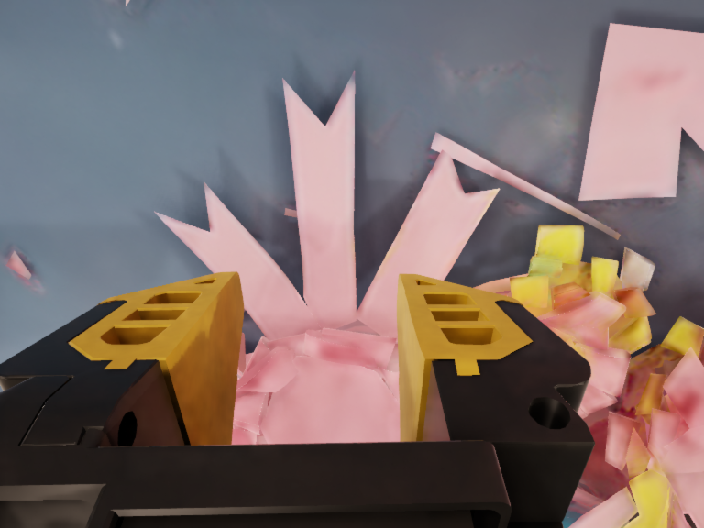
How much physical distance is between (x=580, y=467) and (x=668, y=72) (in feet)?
0.520

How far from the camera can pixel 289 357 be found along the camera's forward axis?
0.223 meters

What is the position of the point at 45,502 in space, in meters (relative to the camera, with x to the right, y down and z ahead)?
(-0.040, 0.031, 0.068)

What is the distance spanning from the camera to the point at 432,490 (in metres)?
0.060

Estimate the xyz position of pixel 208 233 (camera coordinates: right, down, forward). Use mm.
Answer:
(-60, -13, 217)

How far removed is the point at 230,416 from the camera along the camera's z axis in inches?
5.16

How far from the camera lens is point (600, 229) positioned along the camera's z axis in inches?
8.87

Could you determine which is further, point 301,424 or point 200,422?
point 301,424

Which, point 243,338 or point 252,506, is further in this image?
point 243,338

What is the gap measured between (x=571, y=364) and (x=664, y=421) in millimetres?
178

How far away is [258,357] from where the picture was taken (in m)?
0.226

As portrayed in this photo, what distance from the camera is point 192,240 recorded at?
0.717 feet

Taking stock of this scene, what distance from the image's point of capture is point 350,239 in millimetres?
218

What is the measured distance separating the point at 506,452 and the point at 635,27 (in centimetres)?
15.6

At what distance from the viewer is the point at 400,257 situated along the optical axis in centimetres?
21.8

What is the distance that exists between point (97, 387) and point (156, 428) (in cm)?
1.4

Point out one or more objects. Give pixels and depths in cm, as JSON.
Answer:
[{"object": "notched pink paper offcut", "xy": [627, 128], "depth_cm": 19.2}]

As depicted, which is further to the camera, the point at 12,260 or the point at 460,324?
the point at 12,260
